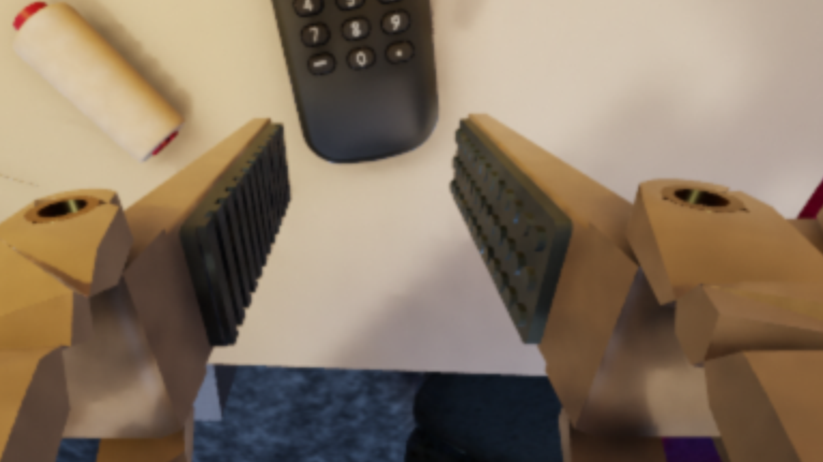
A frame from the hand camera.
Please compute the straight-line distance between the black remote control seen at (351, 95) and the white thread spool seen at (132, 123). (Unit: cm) Just about 8.1 cm.
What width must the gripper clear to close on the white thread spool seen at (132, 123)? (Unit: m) Best guess: 0.024 m.
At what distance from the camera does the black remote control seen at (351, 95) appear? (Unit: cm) I'd say 14.8 cm.
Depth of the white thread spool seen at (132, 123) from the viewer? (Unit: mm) Roughly 149 mm from the viewpoint.
